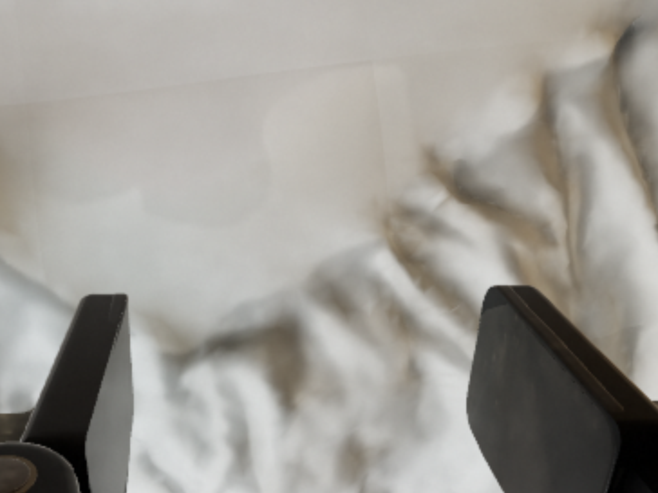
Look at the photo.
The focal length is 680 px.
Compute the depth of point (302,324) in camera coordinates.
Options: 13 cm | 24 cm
24 cm
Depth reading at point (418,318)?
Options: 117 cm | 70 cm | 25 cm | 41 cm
25 cm
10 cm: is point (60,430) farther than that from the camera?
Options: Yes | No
No
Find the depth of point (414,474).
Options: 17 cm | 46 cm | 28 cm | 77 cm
28 cm
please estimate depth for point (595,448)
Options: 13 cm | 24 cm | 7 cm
7 cm
